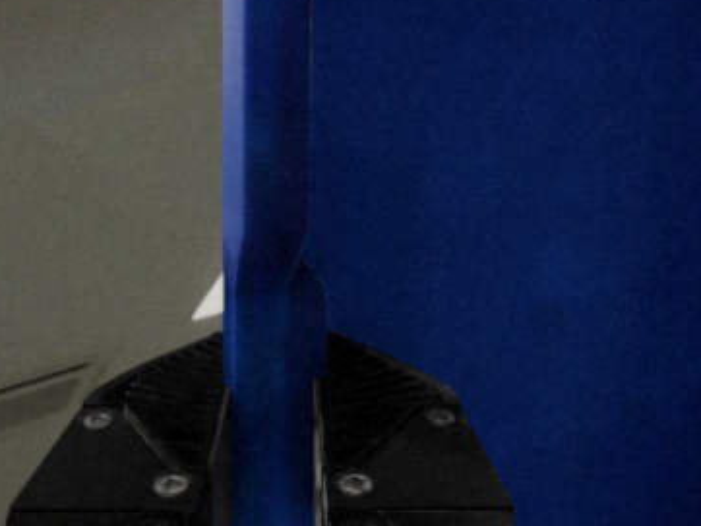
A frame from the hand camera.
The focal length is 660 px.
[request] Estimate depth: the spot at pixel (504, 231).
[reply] 218 mm
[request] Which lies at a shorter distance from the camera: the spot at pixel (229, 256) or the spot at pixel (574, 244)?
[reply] the spot at pixel (229, 256)
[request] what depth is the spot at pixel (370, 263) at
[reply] 200 mm
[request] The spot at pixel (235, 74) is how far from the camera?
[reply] 102 mm
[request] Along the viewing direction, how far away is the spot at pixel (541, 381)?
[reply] 235 mm
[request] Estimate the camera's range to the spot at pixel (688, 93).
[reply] 241 mm
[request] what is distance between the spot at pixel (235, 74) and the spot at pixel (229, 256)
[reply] 31 mm
